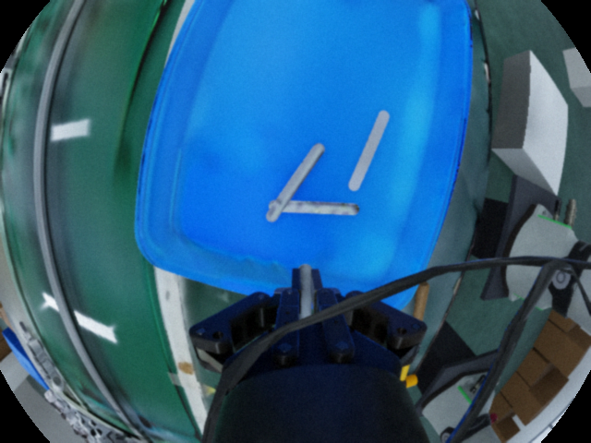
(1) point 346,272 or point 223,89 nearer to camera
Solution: Point 223,89.
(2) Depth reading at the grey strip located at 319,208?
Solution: 247 mm.
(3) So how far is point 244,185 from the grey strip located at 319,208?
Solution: 86 mm.
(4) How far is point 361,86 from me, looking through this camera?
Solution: 217 mm.
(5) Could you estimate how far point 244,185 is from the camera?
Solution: 242 mm.
